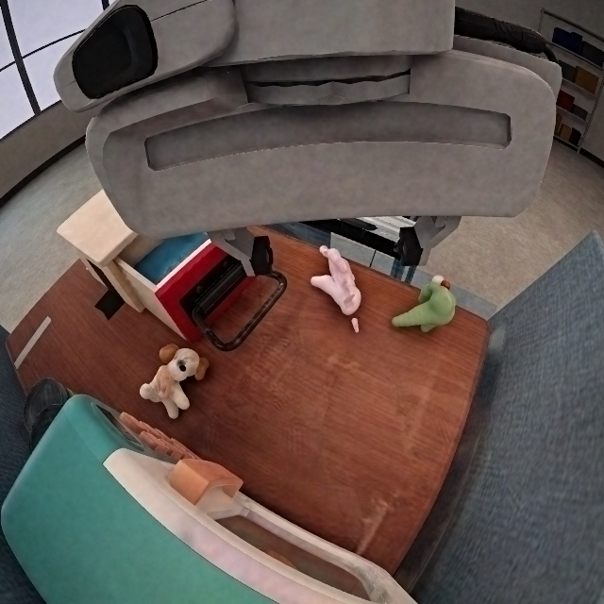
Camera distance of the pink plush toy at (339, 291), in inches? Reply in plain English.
12.1 inches or so.
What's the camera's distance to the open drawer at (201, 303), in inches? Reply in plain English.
Somewhere near 10.6 inches.
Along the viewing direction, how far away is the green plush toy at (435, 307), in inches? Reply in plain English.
Its depth is about 10.2 inches.
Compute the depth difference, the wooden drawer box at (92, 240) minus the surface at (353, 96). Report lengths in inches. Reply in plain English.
Roughly 7.5 inches farther from the camera.
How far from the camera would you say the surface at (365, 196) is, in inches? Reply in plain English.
It's roughly 4.5 inches from the lens.
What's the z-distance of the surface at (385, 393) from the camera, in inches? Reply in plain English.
Close to 10.2 inches.
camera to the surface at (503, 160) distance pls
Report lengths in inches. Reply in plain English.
It's roughly 3.6 inches from the lens.
